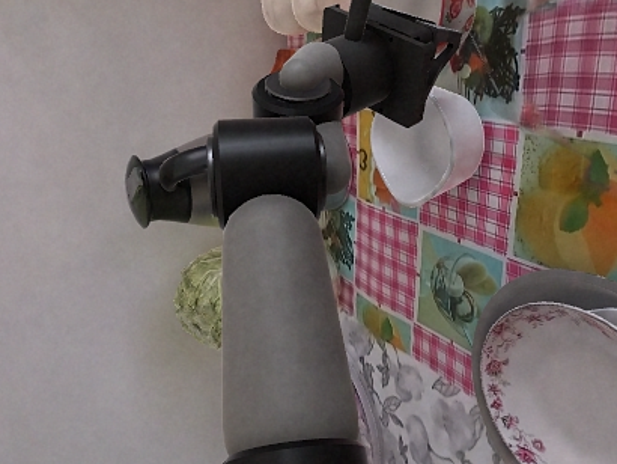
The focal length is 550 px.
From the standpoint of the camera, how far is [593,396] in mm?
454

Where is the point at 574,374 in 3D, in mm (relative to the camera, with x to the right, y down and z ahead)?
(221, 118, 465)

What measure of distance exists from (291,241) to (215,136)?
0.236 ft

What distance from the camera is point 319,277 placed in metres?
0.266

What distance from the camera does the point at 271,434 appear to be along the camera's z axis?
223mm

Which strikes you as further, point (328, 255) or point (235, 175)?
point (328, 255)

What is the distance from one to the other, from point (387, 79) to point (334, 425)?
0.870ft

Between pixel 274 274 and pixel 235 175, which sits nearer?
pixel 274 274

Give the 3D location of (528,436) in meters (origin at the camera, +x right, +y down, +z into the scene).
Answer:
(0.200, 0.185, 0.506)

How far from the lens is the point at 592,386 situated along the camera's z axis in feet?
1.486

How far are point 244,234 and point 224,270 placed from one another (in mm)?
21

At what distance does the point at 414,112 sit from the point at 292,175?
0.163 m

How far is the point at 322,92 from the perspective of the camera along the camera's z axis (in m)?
0.333

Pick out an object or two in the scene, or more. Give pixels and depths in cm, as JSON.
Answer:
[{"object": "pink floral round plate", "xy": [571, 368], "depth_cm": 46.6}]

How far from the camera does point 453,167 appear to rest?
0.482 m

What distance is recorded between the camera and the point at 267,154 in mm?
286

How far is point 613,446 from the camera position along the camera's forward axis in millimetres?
449

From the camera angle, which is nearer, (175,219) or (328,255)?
(175,219)
